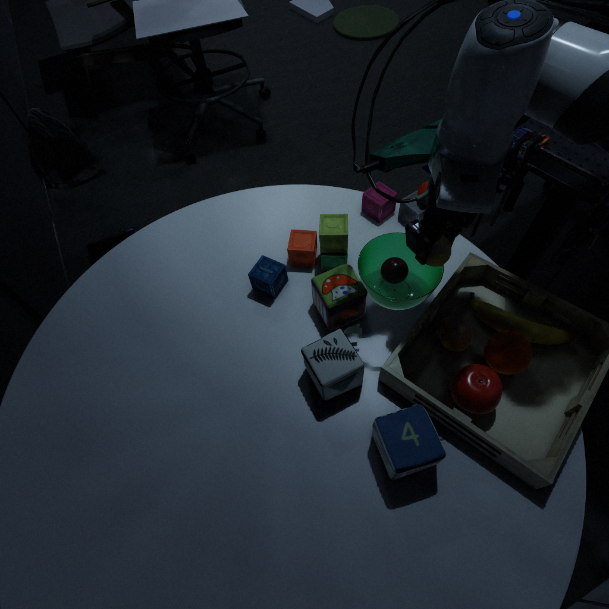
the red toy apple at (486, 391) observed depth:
24.1 inches
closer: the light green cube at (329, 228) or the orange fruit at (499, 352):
The orange fruit
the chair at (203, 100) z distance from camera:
79.1 inches
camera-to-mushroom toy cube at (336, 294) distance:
28.0 inches
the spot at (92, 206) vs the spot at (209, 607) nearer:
The spot at (209, 607)
